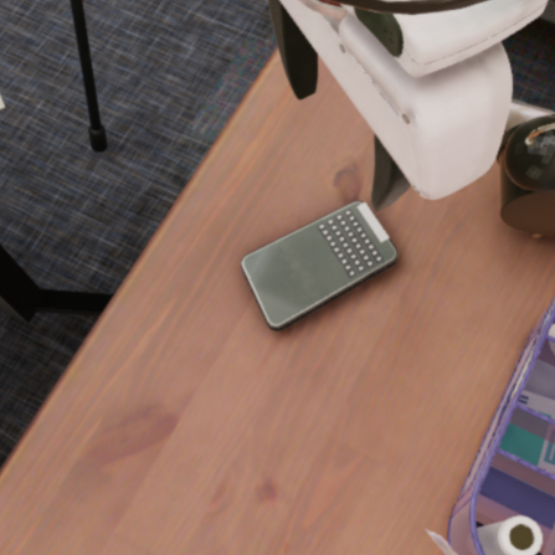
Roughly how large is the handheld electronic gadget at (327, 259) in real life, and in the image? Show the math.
Physical span ≈ 10.3 cm
Endpoints: (254, 296), (384, 231)
Span in pixels = √((384 − 254)² + (296 − 231)²) = 145 px
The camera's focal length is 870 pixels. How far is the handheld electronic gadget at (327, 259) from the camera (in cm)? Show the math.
Distance from the camera = focal length × physical span ÷ span in pixels = 870 × 10.3 ÷ 145 = 61.8 cm
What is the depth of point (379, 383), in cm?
58.9
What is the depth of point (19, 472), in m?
0.568
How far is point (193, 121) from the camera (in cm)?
152.0
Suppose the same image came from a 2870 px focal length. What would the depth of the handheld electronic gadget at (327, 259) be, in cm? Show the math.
Distance from the camera = focal length × physical span ÷ span in pixels = 2870 × 10.3 ÷ 145 = 203.9 cm
